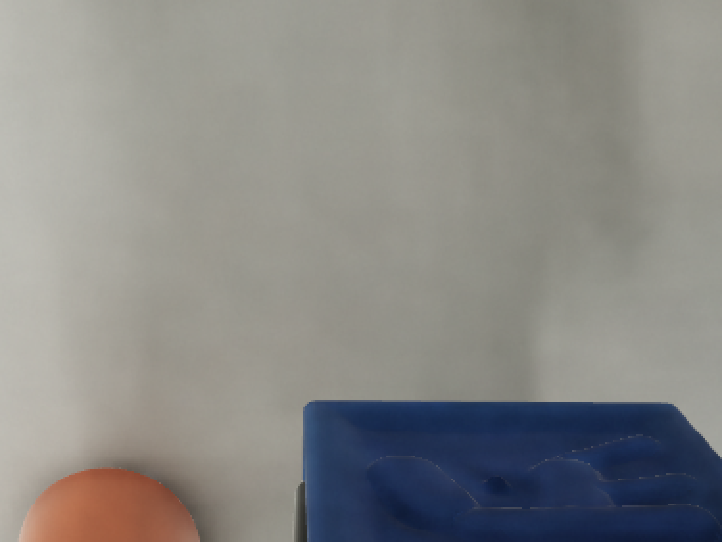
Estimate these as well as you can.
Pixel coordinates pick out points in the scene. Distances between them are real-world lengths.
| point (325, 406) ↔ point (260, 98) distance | 10 centimetres |
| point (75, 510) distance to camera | 27 centimetres |
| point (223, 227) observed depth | 27 centimetres |
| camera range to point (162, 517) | 27 centimetres |
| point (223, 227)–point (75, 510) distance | 7 centimetres |
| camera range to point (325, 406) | 18 centimetres |
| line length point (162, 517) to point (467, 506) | 14 centimetres |
